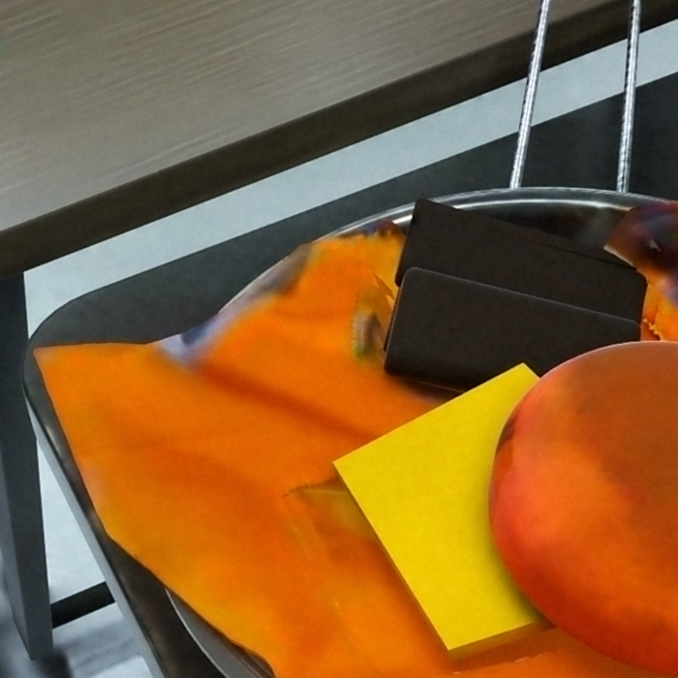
* **the point at [578, 347] distance to camera:** 36.1 centimeters
* **distance camera to the point at [450, 122]:** 153.8 centimeters
* **range to the point at [664, 674]:** 29.6 centimeters
* **distance between the point at [544, 524] and the point at [666, 71]:** 130.4 centimeters
* **viewer distance to the point at [403, 381]:** 36.1 centimeters
* **sensor-to-point at [666, 71] distance:** 156.0 centimeters
